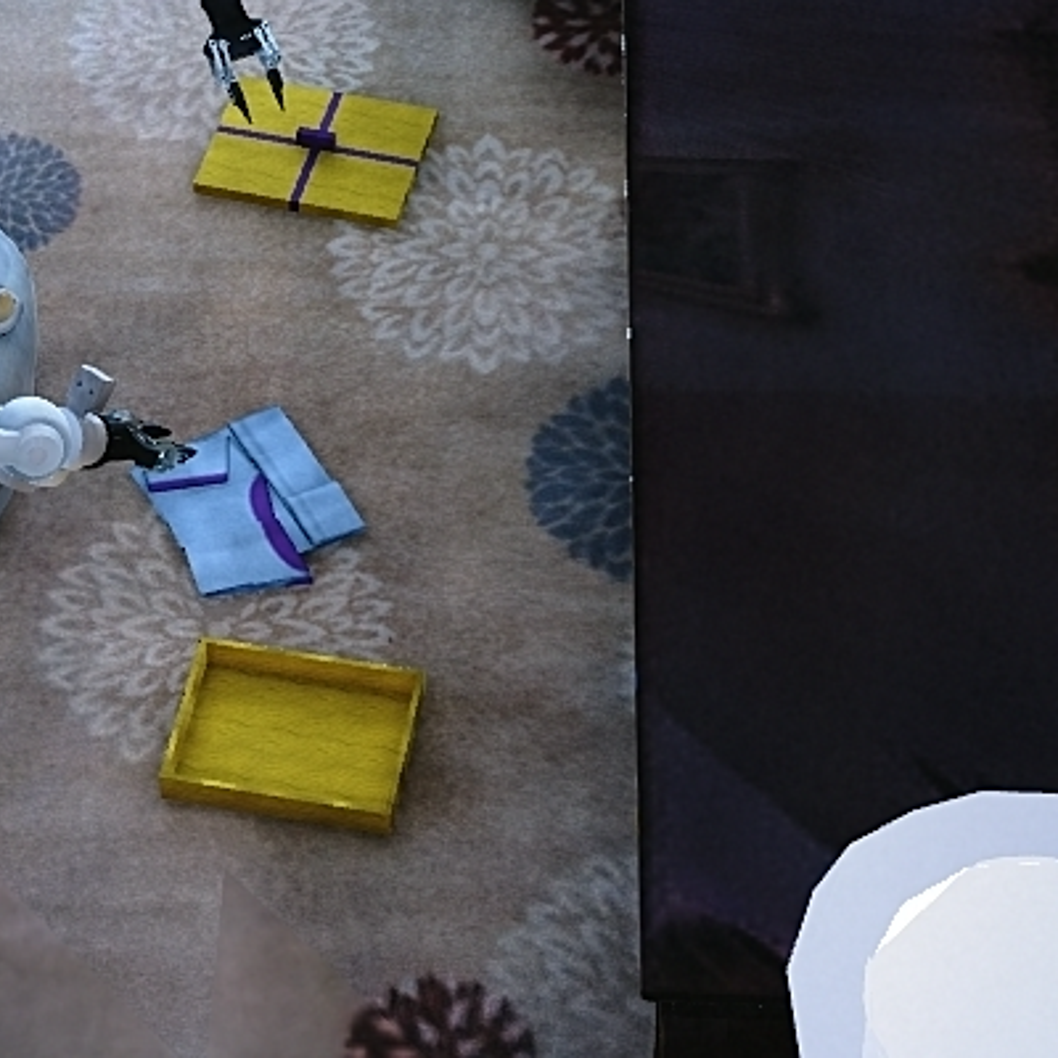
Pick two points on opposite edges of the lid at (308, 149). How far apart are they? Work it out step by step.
Real span ≈ 30.3 cm
Edges: (214, 132), (417, 170)
Span in pixels = √((417 − 214)² + (170 − 132)²) = 207 px
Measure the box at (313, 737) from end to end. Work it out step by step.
Real span ≈ 29.2 cm
Edges: (177, 715), (409, 753)
Span in pixels = √((409 − 177)² + (753 − 715)²) = 235 px
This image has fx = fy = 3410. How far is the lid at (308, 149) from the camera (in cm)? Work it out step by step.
Distance = focal length × real span / span in pixels = 3410 × 30.3 / 207 = 499.1 cm
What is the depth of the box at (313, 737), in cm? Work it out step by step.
Distance = focal length × real span / span in pixels = 3410 × 29.2 / 235 = 423.7 cm
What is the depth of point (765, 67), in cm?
425.5
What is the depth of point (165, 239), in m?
4.823
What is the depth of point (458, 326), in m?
4.690
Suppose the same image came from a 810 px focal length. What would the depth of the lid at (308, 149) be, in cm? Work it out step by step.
Distance = focal length × real span / span in pixels = 810 × 30.3 / 207 = 118.6 cm
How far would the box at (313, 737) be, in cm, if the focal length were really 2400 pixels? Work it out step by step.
Distance = focal length × real span / span in pixels = 2400 × 29.2 / 235 = 298.2 cm
